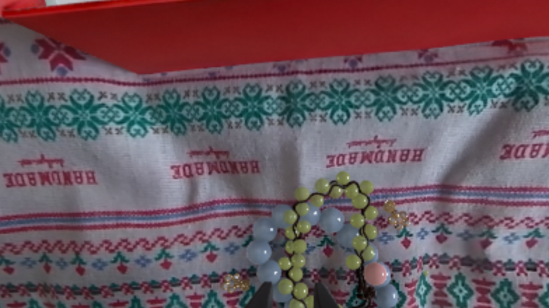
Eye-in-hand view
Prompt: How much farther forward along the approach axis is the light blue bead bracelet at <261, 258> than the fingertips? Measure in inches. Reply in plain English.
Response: To be level with the light blue bead bracelet at <261, 258>, the gripper must still advance 1.0 inches.

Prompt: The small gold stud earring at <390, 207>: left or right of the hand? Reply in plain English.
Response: With respect to the fingers, the small gold stud earring at <390, 207> is located on the right.

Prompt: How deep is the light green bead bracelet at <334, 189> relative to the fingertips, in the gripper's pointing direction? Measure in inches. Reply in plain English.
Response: Along where the gripper points, the separation between its tips and the light green bead bracelet at <334, 189> is 1.4 inches.

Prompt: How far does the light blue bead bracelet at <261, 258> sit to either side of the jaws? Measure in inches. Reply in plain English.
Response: The lateral offset of the light blue bead bracelet at <261, 258> from the gripper fingertips is 0.6 inches left.

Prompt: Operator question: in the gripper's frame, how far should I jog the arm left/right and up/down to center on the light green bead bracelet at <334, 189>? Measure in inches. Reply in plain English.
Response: The in-plane displacement from the gripper axis to the light green bead bracelet at <334, 189> amounts to 0.7 inches right and 1.0 inches up.

